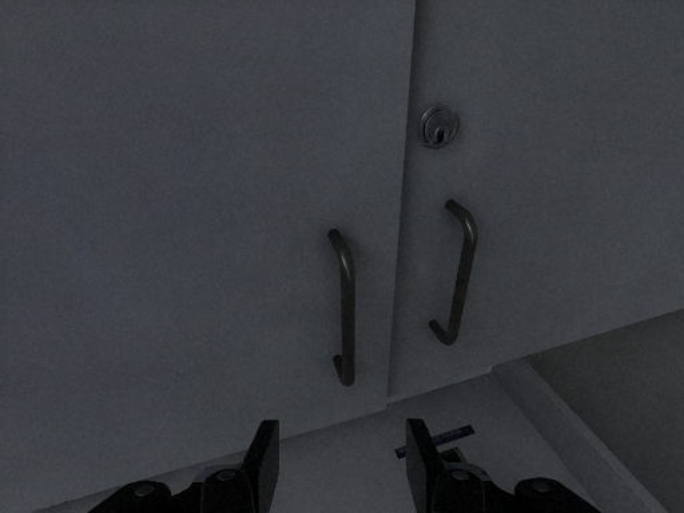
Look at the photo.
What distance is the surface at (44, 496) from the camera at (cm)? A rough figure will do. I'd estimate 27 centimeters.
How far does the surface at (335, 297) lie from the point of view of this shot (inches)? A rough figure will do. Roughly 10 inches.
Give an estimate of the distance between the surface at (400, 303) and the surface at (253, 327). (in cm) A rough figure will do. Just about 10 centimeters.
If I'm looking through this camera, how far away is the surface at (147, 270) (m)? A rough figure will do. The camera is 0.20 meters from the surface at (147, 270).
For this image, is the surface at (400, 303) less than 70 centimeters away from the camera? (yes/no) Yes.
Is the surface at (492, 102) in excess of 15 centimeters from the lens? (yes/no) Yes.
